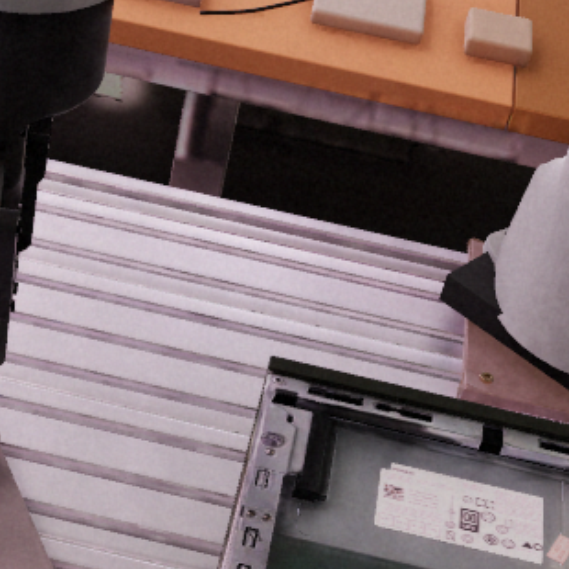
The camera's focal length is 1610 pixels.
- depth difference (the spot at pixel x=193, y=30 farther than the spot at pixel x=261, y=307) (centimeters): 35
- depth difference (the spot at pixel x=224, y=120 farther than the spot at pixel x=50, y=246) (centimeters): 41
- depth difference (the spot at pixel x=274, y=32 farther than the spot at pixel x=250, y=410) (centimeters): 45
